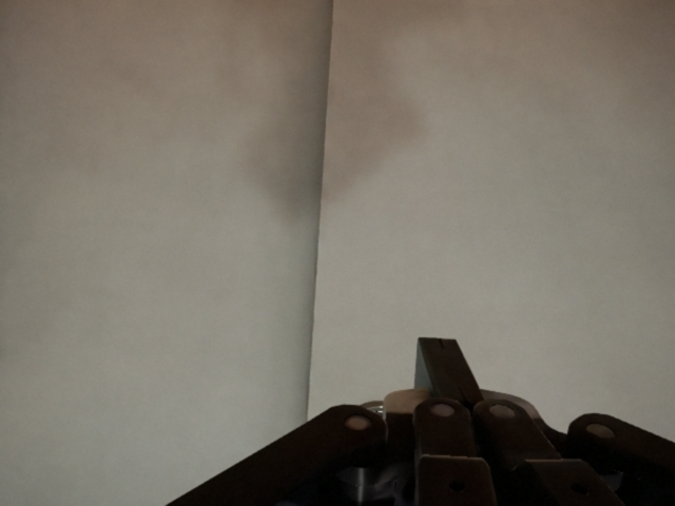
Can you estimate how far the point at column 671, row 205 is from the point at column 83, row 326 in mm? Digits only.
=> 594
Can you estimate how far the point at column 533, row 483 is from the point at column 237, row 386 in mm? Digits only.
=> 410
Can you estimate how far the point at column 573, row 366 is from the point at column 674, row 142 in mm? Digits only.
=> 358
Depth to the point at column 533, row 483, please. In mm, please. Digits only.
=> 93
